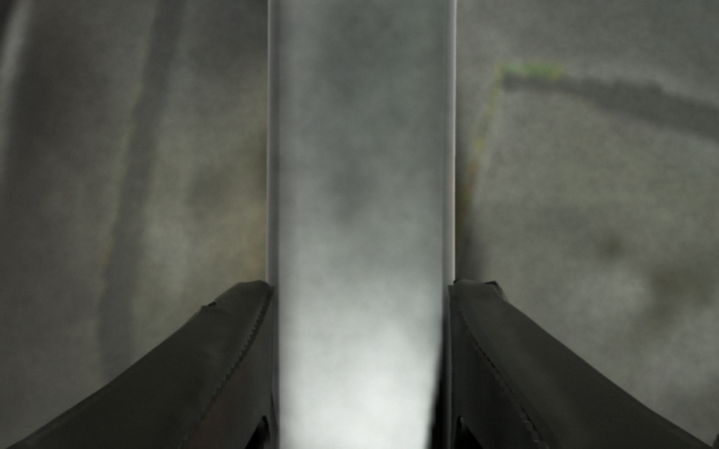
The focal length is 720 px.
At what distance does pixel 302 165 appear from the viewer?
0.245 feet

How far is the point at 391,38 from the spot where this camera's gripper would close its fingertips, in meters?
0.032

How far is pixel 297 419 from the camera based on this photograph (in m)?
0.070

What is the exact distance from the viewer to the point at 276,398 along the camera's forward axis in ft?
0.231

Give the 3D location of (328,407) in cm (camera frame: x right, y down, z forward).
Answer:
(-0.3, 1.8, 7.0)

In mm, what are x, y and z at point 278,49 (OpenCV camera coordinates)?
(-9, -19, 77)

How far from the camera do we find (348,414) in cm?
7.0

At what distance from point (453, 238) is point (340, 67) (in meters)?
0.022

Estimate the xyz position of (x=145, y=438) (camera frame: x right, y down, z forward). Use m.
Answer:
(-0.012, 0.012, 0.040)

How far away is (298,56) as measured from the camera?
0.077m

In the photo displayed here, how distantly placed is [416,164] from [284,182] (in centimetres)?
1.4

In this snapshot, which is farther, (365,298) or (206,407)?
(365,298)

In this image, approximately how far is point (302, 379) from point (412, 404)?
0.43 inches

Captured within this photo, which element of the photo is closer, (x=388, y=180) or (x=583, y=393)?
(x=583, y=393)

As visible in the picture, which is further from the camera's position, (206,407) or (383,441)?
(383,441)

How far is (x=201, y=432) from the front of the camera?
0.044 m

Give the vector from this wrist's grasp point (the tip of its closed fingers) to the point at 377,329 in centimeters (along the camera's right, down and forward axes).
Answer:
(0.2, -0.1, -0.6)

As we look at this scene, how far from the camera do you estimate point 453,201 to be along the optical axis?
0.246ft

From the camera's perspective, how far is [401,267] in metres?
0.073

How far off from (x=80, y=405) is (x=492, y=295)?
0.128 feet

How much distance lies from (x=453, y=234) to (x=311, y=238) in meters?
0.015

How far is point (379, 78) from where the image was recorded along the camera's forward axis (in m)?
0.076
